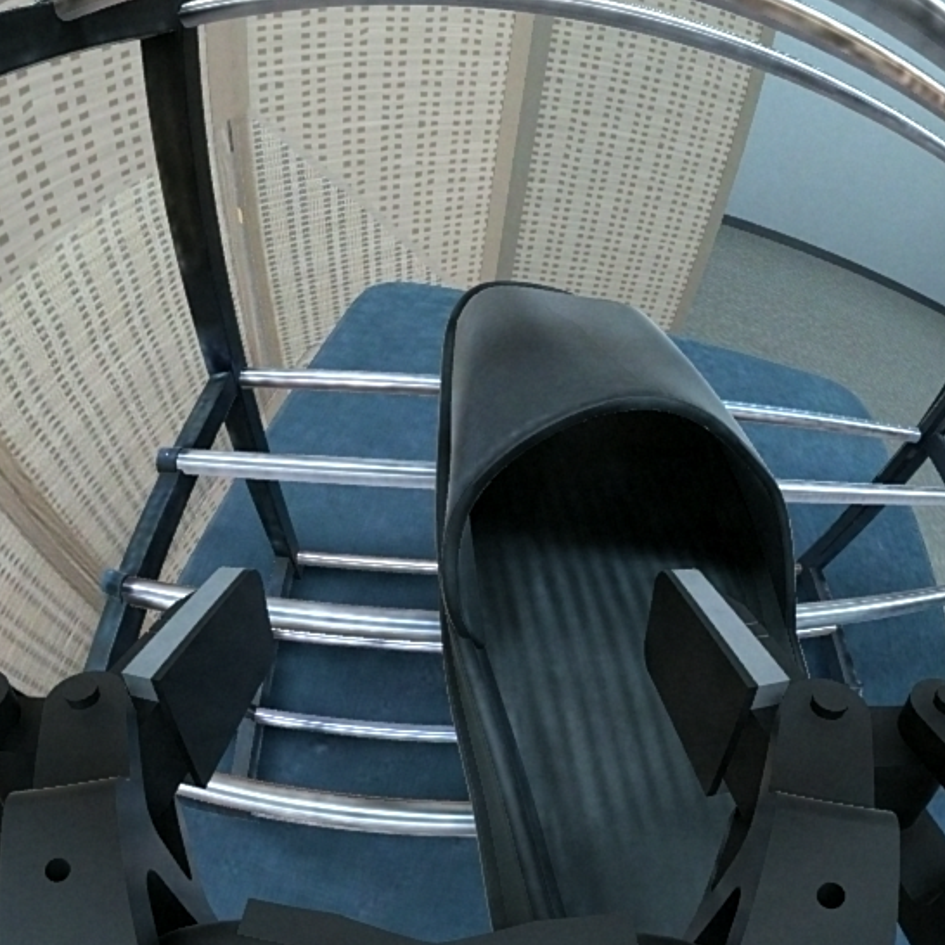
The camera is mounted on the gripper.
Please say distance from gripper finger tip until the shoe rack near x=156, y=9. Answer in mm. 189
The spot at x=206, y=173 sits on which side of the fingers, left or right? left
Out of the spot at x=269, y=457 and the spot at x=899, y=604, which is closer to the end effector? spot at x=269, y=457
wrist cam: the spot at x=206, y=173 above or below the jaws' center line, how far
Answer in mm. Use signs: + is down. -117
